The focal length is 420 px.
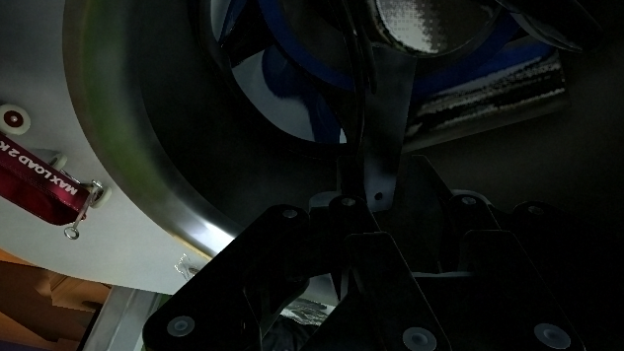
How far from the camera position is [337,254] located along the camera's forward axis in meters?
0.13

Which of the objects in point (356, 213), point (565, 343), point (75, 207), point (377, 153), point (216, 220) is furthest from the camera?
point (75, 207)

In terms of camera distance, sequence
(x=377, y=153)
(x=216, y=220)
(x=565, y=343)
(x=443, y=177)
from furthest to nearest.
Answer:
(x=443, y=177) → (x=377, y=153) → (x=216, y=220) → (x=565, y=343)

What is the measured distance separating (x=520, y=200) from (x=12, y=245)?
1.869 ft

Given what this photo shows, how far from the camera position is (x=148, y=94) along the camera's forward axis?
0.381ft

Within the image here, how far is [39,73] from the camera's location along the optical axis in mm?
258

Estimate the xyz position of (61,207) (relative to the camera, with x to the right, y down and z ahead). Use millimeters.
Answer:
(-203, 26, 339)

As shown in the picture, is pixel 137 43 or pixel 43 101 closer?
pixel 137 43

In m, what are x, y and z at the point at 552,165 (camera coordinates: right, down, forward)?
(0.096, -0.004, 0.166)

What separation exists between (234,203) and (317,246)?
0.05 m

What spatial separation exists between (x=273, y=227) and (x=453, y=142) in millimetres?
127

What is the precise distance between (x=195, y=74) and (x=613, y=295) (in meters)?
0.15

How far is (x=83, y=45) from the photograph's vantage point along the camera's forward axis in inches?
3.32

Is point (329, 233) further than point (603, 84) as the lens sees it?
No

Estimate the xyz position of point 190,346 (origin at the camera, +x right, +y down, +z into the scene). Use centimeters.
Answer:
(-2.3, 3.3, 8.0)

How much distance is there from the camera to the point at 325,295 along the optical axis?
0.17 metres

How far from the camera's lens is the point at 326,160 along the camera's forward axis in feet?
0.67

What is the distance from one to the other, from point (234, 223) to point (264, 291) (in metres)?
0.06

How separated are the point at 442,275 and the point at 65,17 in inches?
3.90

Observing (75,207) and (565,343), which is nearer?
(565,343)

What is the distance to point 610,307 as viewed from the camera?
0.12 metres

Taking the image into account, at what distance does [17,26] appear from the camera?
23.1 cm

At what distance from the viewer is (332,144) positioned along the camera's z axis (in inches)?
8.06
